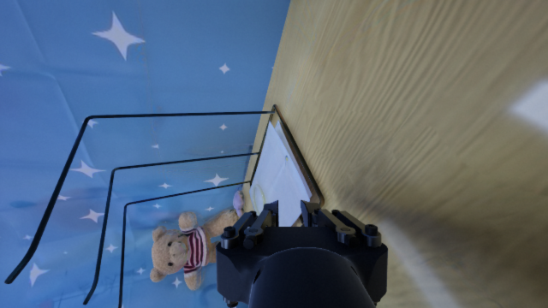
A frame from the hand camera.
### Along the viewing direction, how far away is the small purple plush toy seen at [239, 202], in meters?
0.655 m

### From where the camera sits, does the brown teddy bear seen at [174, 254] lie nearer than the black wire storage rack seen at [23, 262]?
no

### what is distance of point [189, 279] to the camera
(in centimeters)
68.9 cm

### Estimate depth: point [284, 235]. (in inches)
5.0 in

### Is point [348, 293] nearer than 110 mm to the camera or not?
yes

